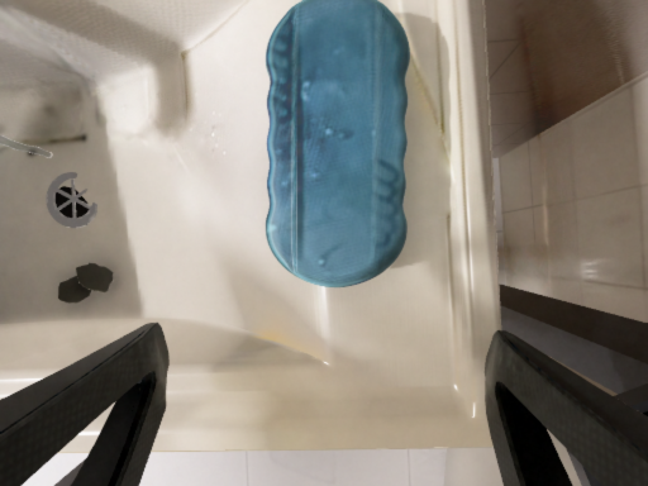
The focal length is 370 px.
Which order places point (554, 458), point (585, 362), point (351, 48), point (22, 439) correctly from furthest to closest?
point (585, 362) → point (351, 48) → point (554, 458) → point (22, 439)

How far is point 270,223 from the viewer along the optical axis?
167 mm

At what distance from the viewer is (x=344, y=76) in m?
0.156

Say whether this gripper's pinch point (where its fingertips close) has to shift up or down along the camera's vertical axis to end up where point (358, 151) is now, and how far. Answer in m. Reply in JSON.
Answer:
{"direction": "up", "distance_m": 0.066}

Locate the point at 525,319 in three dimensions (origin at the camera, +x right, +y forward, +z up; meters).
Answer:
(0.219, 0.402, -0.083)

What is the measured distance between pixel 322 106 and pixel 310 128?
1.0cm

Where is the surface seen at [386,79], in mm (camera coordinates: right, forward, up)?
(26, 157, 69)

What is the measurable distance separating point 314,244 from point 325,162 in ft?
0.117

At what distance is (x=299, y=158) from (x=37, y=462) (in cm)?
12.8

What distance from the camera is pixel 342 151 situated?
157 millimetres

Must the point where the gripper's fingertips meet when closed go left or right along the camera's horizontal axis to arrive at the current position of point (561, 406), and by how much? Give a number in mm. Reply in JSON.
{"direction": "right", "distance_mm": 42}

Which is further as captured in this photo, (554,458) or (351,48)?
(351,48)

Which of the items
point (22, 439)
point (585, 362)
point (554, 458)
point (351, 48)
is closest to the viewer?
point (22, 439)

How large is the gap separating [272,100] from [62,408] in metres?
0.136

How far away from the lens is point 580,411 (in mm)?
60

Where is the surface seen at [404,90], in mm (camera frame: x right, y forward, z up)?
(34, 158, 65)

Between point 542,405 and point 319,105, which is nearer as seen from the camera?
point 542,405

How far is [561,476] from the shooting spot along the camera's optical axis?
0.252ft

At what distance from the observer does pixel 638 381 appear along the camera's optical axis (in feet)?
0.838

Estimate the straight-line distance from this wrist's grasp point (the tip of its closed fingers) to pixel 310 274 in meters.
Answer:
0.070

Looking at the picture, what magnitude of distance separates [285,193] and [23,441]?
12.4 centimetres

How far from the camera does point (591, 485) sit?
183mm

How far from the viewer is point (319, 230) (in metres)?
0.162

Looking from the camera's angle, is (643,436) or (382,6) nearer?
(643,436)

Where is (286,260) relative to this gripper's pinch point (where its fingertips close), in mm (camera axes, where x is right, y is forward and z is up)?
(-16, 71, 20)

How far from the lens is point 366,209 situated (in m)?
0.159
